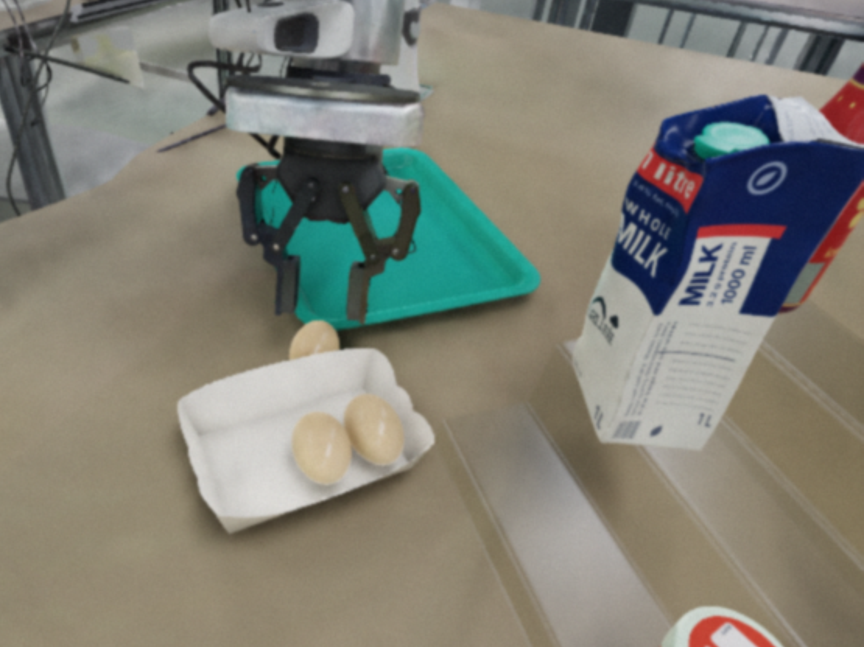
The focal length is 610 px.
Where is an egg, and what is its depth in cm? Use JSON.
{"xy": [313, 453], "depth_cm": 42.8}
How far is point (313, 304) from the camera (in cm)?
60.8
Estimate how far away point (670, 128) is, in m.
0.32
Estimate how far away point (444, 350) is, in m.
0.57
